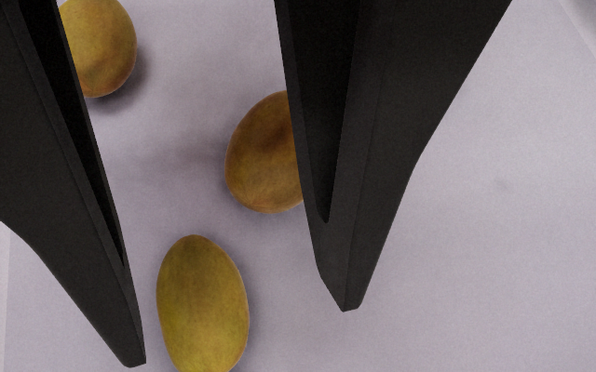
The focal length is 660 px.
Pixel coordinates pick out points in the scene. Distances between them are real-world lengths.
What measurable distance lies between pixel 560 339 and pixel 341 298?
3.37 inches

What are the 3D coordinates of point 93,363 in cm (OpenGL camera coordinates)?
(-4.9, -4.2, -15.6)

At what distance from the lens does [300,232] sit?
0.181m

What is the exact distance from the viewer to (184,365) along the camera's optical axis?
144 millimetres

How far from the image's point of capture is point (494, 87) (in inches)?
8.55

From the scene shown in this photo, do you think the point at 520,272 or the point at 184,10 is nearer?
the point at 520,272

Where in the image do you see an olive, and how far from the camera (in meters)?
(193,295), 0.145 meters

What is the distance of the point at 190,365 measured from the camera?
143 mm

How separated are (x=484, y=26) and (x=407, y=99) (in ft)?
0.039

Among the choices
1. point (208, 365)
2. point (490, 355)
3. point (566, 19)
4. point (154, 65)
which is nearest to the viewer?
point (208, 365)

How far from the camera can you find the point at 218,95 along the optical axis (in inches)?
8.20

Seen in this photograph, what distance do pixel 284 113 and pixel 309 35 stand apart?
0.061 m

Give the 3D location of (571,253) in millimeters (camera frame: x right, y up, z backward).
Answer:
(76, -19, -182)

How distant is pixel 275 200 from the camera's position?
167 millimetres

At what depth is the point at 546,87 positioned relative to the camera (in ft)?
0.717

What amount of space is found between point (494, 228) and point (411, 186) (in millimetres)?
26

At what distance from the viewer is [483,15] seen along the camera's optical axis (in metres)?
0.073

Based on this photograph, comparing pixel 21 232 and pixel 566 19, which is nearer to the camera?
pixel 21 232
